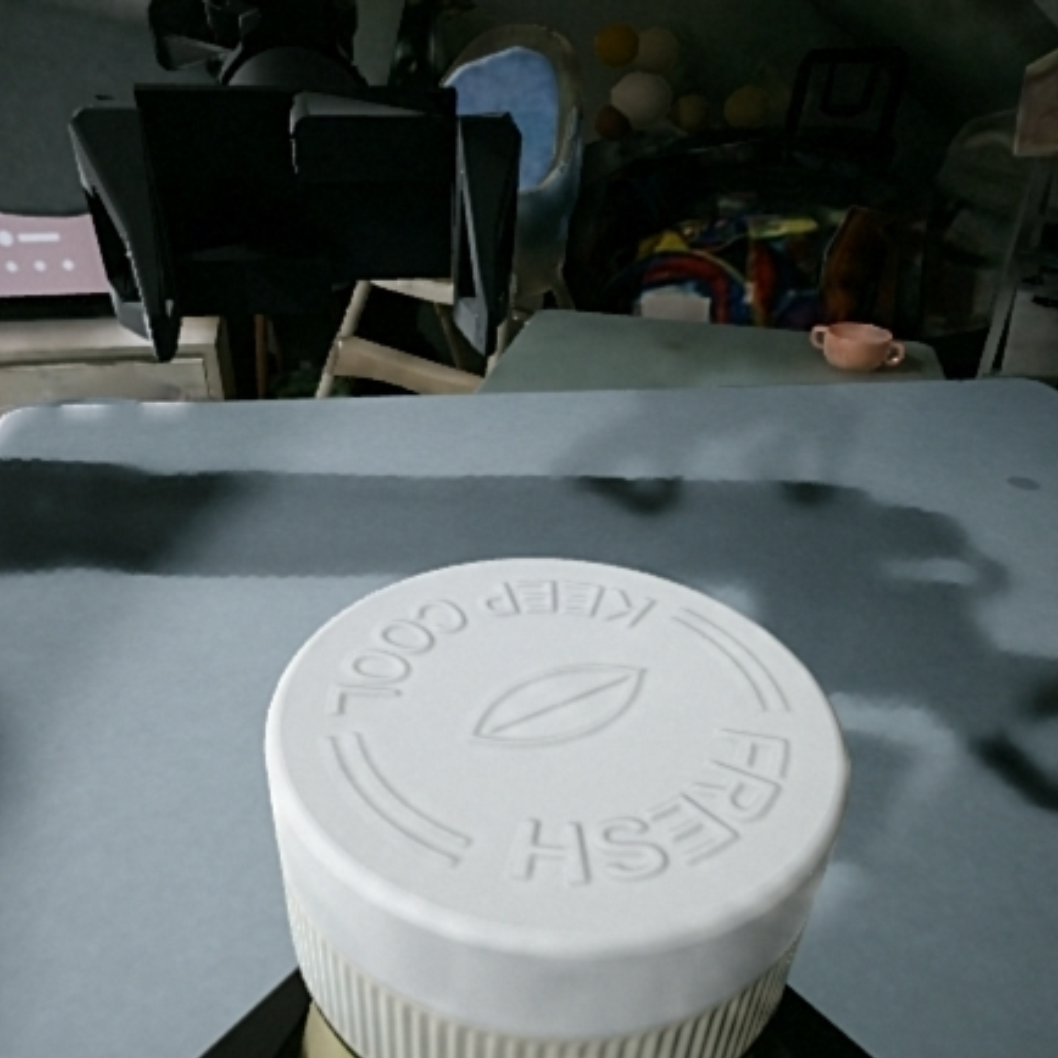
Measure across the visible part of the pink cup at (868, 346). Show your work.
Actual span ≈ 14.7 cm
Edges: (814, 346), (904, 346)
Span in the image = 904 − 814 = 90 px
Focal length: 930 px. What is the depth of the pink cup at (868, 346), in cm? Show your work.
Distance from the camera = focal length × actual span / span in the image = 930 × 14.7 / 90 = 151.9 cm
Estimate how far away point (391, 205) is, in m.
0.333
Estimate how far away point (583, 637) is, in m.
0.072
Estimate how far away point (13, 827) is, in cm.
32.3
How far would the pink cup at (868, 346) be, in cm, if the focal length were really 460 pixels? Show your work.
Distance from the camera = focal length × actual span / span in the image = 460 × 14.7 / 90 = 75.1 cm
